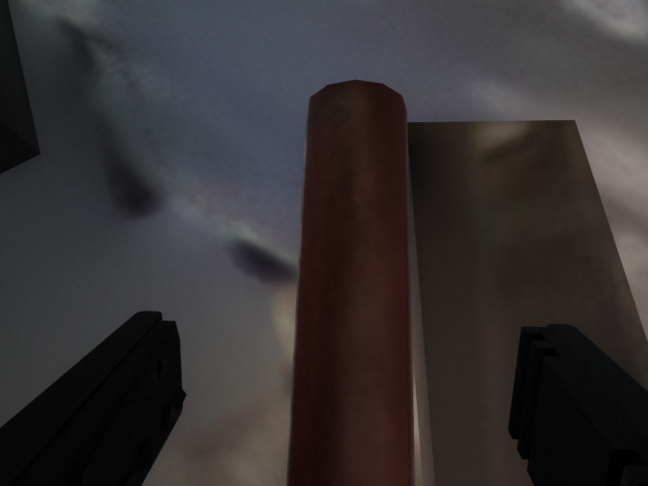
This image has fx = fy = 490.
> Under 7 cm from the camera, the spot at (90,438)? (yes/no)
yes
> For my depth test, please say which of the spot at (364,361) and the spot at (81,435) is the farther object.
the spot at (364,361)
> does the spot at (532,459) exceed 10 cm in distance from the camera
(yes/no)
no
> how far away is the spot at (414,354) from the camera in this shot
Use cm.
10.9 cm
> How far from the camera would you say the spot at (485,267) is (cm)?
9.9 cm
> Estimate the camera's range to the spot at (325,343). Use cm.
7.5 cm
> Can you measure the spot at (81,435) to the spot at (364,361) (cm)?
4.0 cm
